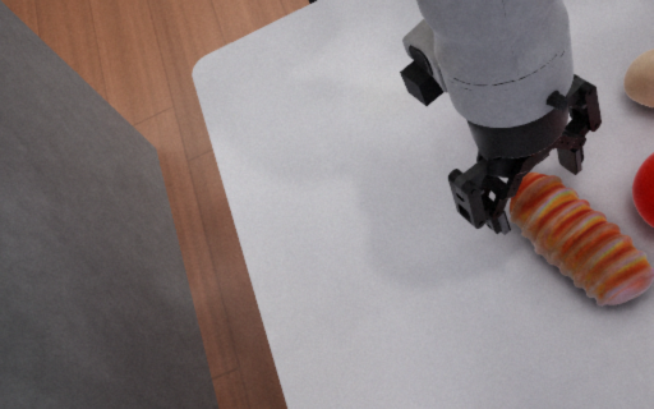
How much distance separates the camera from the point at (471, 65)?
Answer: The depth is 400 mm.
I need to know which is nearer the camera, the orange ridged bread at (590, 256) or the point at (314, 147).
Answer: The closer one is the orange ridged bread at (590, 256).
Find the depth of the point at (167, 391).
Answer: Roughly 1209 mm.
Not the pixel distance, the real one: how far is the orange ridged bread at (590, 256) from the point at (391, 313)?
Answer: 188 mm
